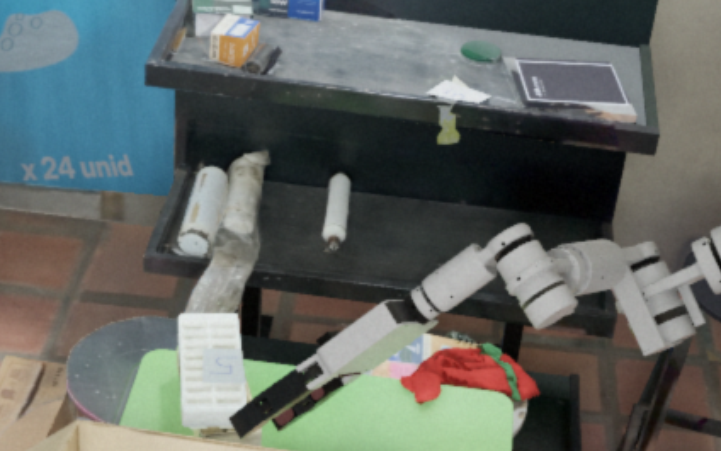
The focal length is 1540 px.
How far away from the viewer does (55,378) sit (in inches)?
127.36

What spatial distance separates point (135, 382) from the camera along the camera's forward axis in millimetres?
2639

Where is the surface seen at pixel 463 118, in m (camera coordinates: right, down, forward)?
(0.185, -0.193, 2.783)

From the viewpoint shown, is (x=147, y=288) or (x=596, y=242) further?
(x=147, y=288)

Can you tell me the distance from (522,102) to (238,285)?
2.105 feet

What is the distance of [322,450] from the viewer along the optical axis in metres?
2.535

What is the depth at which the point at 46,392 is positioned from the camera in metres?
3.198

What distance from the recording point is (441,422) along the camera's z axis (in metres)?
2.614

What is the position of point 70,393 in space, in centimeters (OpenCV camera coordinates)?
(-50.0, 29.1, 266.6)

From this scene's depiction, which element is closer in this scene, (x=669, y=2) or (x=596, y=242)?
(x=596, y=242)

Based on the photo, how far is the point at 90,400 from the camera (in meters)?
2.655

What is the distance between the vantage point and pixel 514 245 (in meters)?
2.012

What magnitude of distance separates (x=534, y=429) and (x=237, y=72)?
1.101 m

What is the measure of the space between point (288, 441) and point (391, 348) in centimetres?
48.6

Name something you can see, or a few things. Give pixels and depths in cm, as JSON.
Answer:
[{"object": "plastic sleeve", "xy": [245, 172], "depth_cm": 321.8}, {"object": "white tube", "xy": [210, 203], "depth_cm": 312.1}]

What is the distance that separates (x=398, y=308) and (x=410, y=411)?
62.2 centimetres

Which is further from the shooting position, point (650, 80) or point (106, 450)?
point (650, 80)

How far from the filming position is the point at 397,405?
264.1 centimetres
